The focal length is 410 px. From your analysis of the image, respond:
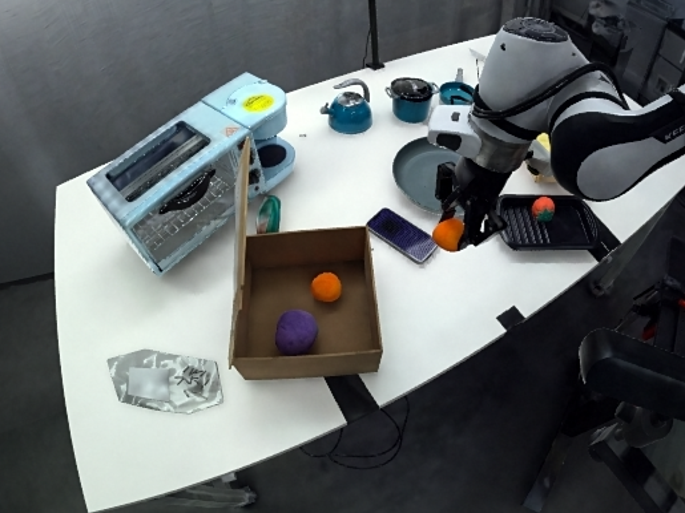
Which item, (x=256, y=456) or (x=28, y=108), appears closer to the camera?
(x=256, y=456)

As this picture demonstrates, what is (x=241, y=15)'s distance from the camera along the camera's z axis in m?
1.308

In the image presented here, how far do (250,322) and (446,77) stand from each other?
958 mm

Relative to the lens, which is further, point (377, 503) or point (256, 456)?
point (377, 503)

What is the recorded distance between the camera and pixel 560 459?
115.1cm

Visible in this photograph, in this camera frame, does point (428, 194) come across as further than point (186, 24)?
No

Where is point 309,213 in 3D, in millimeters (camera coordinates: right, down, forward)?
(-73, -95, 900)

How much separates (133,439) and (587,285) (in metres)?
1.752

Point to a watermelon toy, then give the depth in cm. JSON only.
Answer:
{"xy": [273, 219], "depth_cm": 83.4}

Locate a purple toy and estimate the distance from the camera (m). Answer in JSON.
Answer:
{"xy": [301, 330], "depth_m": 0.672}

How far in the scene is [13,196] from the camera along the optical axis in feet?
4.200

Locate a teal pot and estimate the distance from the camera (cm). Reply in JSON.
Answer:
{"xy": [402, 105], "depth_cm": 101.6}

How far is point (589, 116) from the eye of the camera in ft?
1.052

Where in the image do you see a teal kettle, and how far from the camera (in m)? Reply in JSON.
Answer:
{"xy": [362, 122], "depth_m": 1.023}

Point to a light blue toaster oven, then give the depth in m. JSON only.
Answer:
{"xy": [201, 153], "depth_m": 0.727}

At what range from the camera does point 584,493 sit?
1.130 m

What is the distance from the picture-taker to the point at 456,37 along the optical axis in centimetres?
200.8

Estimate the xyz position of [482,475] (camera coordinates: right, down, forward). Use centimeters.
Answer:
(48.1, 75.6, 122.3)

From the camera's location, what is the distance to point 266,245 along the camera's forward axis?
0.751 meters

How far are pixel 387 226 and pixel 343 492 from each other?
93.4 centimetres

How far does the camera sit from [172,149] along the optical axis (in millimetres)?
830

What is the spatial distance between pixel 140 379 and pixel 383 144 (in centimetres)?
78.5
